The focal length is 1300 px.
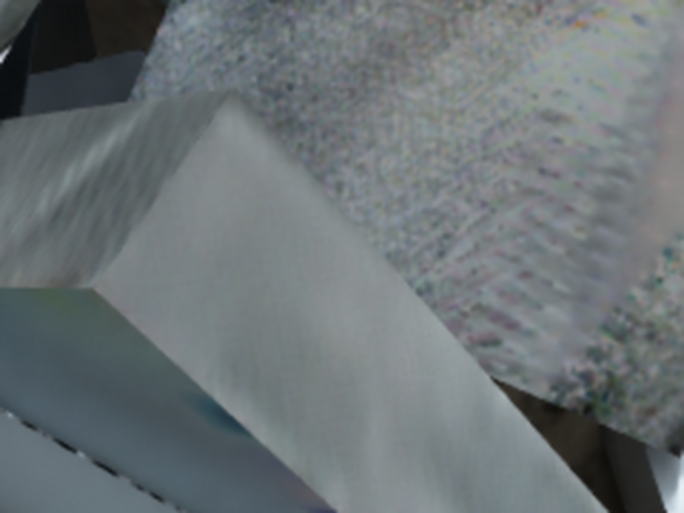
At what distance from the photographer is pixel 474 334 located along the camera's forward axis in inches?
14.95

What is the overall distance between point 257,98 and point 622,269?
0.413 ft

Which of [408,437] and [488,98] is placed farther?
[488,98]

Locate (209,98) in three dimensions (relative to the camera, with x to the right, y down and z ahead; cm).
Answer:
(-2.6, -3.2, 26.0)

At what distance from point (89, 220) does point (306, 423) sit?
0.197 ft

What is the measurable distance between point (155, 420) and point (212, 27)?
17.1 centimetres

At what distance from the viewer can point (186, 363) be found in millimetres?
248

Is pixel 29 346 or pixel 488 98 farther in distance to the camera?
pixel 488 98

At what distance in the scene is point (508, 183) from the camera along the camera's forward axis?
0.381 meters

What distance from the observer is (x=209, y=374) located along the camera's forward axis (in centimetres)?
25.2

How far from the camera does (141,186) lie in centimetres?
25.1

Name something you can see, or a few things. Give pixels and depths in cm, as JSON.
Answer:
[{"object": "box", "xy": [292, 374], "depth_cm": 26.6}]

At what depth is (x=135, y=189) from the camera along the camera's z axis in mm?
251

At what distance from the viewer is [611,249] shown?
1.213 feet

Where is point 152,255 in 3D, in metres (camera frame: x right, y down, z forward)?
(-0.035, 0.000, 0.243)

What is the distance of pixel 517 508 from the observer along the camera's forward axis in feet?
1.039

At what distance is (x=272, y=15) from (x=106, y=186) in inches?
6.44
